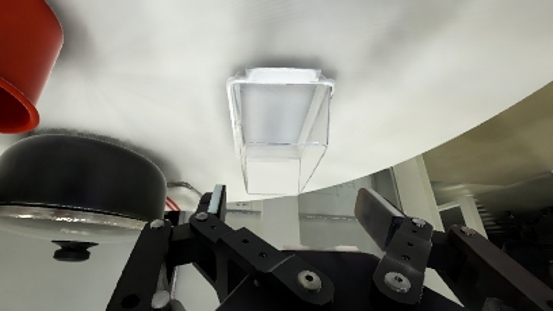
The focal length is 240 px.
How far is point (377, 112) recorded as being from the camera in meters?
0.305

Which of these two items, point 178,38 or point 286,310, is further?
point 178,38

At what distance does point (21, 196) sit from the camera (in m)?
0.244

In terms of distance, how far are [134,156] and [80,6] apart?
0.218 m

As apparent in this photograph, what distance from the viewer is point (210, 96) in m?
0.262

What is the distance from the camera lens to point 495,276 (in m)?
0.093

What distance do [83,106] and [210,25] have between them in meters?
0.193

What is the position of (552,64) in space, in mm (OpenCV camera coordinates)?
(244, -81, 254)

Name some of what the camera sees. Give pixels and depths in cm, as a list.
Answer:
- clear box (292, 131): 20.8 cm
- glass pot lid (79, 229): 27.0 cm

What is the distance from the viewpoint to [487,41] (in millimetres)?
226

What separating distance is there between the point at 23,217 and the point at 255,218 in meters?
1.080

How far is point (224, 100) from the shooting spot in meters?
0.270

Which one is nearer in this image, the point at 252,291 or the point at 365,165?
the point at 252,291

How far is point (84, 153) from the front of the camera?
0.290 meters

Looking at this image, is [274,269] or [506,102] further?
[506,102]

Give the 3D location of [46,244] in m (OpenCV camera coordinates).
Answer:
(-1.046, 0.403, 0.964)

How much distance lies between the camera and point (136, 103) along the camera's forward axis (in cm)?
26.4

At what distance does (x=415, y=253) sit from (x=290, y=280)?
0.050 meters
